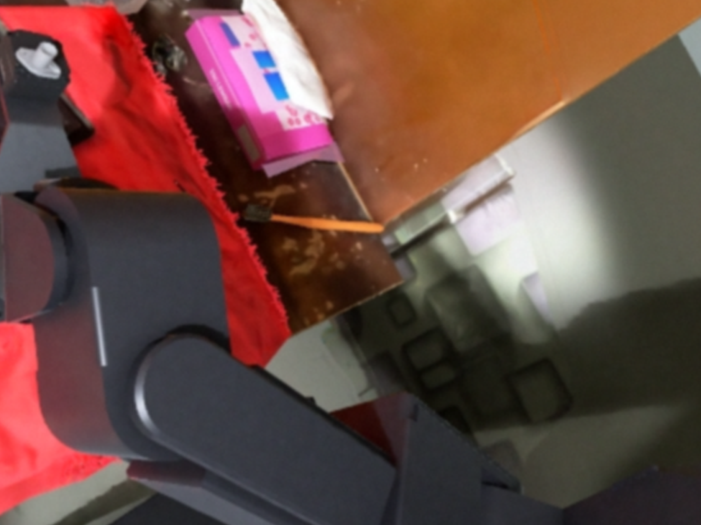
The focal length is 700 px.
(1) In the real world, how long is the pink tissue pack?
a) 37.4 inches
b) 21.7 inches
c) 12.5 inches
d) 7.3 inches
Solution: d) 7.3 inches
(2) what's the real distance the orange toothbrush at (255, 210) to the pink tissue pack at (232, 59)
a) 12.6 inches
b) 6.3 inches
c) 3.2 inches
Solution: b) 6.3 inches
